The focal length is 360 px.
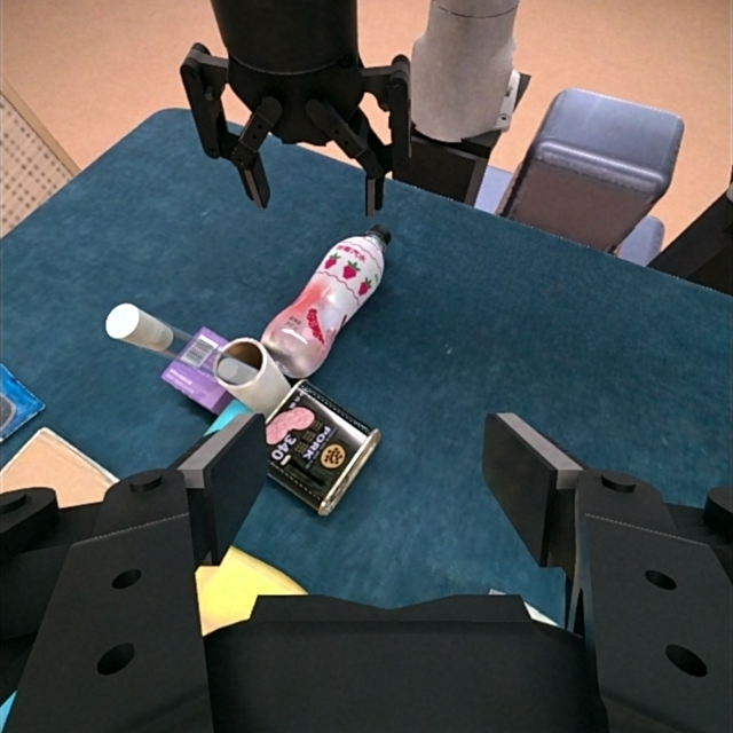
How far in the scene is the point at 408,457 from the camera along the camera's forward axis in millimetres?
366

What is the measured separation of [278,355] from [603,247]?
58.9 cm

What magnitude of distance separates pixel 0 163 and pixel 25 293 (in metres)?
0.564

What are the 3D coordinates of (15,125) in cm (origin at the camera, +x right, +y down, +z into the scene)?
(-76.2, -52.3, 77.2)

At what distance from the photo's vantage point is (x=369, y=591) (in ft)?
1.047

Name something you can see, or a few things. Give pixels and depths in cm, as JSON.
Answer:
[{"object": "clear tube", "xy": [163, 346], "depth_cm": 21.6}]

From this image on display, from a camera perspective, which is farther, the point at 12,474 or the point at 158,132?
the point at 158,132

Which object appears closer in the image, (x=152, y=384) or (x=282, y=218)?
(x=152, y=384)

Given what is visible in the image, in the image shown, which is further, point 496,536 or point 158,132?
point 158,132

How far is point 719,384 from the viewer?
0.392 m

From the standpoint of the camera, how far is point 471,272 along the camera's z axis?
45.9cm

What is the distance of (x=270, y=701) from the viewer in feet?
0.099

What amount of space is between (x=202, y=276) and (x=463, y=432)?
1.243 ft

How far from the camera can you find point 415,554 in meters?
0.330

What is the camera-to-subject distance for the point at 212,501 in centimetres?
7.1

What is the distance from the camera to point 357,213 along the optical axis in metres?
0.504

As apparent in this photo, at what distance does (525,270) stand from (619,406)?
0.194 meters

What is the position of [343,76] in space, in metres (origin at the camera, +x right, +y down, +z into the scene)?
(-0.014, -0.167, 0.204)
